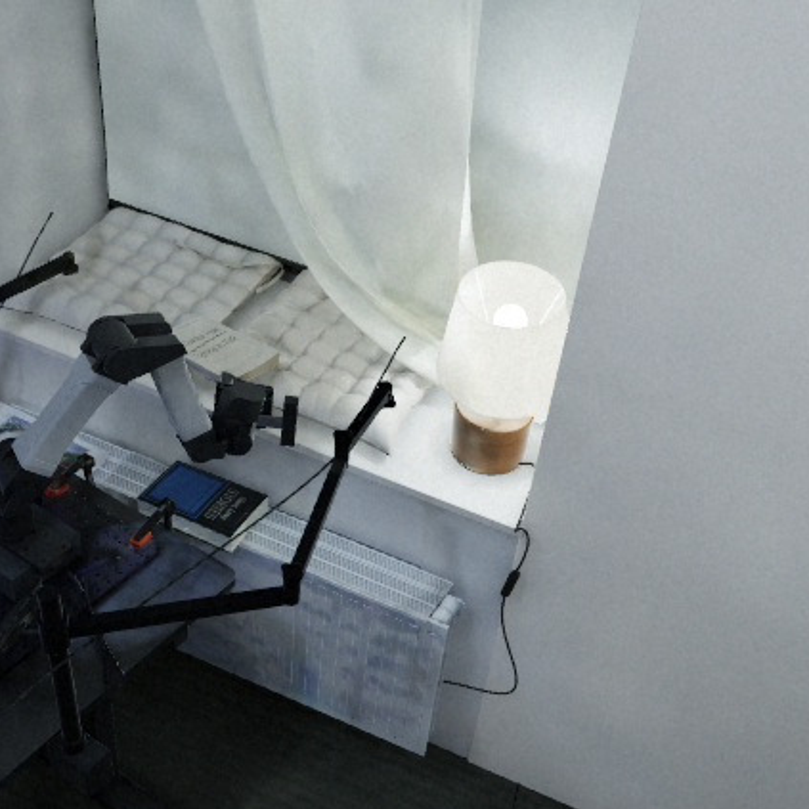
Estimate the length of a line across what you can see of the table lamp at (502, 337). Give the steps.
Physical span ~ 40.1 cm
Edge pixels: (472, 471), (520, 262)
Span in the image = sqrt((520 - 472)**2 + (471 - 262)**2) = 214 px
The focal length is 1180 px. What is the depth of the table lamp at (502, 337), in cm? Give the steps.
Depth = focal length * physical span / span in the image = 1180 * 40.1 / 214 = 221.1 cm
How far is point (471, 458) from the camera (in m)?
2.233
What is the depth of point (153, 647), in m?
1.861
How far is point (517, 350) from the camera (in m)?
2.023
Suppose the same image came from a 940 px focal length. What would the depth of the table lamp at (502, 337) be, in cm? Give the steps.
Depth = focal length * physical span / span in the image = 940 * 40.1 / 214 = 176.1 cm
